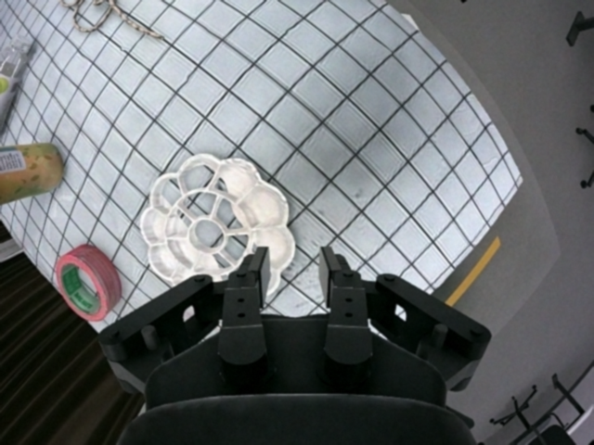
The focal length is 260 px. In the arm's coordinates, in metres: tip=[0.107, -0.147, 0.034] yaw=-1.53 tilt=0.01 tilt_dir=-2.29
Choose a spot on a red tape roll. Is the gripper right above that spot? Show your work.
Red tape roll: at (106, 284)
Spot straight below the gripper: (293, 215)
Offset right in the image ≈ -0.242 m
Offset up in the image ≈ -0.081 m
Image right, in the arm's axes = (cos(yaw), sin(yaw)) = (cos(-1.53), sin(-1.53)) = (0.041, -0.999)
Image up, in the arm's axes = (-sin(yaw), cos(yaw)) = (0.999, 0.041)
Move = offset right × image right + offset up × image up = -0.242 × (0.041, -0.999) + (-0.081) × (0.999, 0.041) = (-0.091, 0.238) m
Target = tip + move = (0.107, -0.147) + (-0.091, 0.238) = (0.016, 0.091) m
Length of the move = √((-0.091)² + 0.238²) = 0.255 m
Lined up (within 0.02 m)? 0.255 ≥ 0.02, so no
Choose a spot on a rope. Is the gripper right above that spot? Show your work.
Rope: at (113, 6)
Spot straight below the gripper: (293, 215)
Offset right in the image ≈ -0.233 m
Offset up in the image ≈ 0.284 m
Image right, in the arm's axes = (cos(yaw), sin(yaw)) = (cos(-1.53), sin(-1.53)) = (0.041, -0.999)
Image up, in the arm's axes = (-sin(yaw), cos(yaw)) = (0.999, 0.041)
Move = offset right × image right + offset up × image up = -0.233 × (0.041, -0.999) + 0.284 × (0.999, 0.041) = (0.274, 0.244) m
Target = tip + move = (0.107, -0.147) + (0.274, 0.244) = (0.381, 0.097) m
Length of the move = √(0.274² + 0.244²) = 0.367 m
Lined up (within 0.02 m)? 0.367 ≥ 0.02, so no
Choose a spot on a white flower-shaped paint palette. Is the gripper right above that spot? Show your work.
White flower-shaped paint palette: at (252, 210)
Spot straight below the gripper: (293, 215)
Offset right in the image ≈ -0.044 m
Offset up in the image ≈ 0.006 m
Image right, in the arm's axes = (cos(yaw), sin(yaw)) = (cos(-1.53), sin(-1.53)) = (0.041, -0.999)
Image up, in the arm's axes = (-sin(yaw), cos(yaw)) = (0.999, 0.041)
Move = offset right × image right + offset up × image up = -0.044 × (0.041, -0.999) + 0.006 × (0.999, 0.041) = (0.004, 0.044) m
Target = tip + move = (0.107, -0.147) + (0.004, 0.044) = (0.111, -0.103) m
Length of the move = √(0.004² + 0.044²) = 0.044 m
Lined up (within 0.02 m)? 0.044 ≥ 0.02, so no
